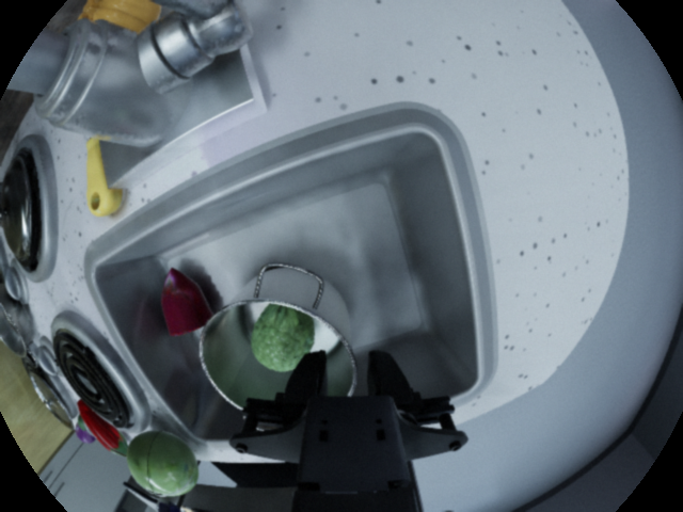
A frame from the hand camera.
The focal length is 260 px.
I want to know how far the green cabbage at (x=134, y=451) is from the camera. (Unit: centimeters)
11 cm
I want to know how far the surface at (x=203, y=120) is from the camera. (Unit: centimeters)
8 cm
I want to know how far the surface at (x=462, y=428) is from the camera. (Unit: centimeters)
87 cm
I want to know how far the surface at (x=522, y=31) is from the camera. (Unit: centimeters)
8 cm
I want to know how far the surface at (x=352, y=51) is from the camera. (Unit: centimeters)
9 cm
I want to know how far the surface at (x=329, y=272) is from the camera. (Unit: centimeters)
18 cm
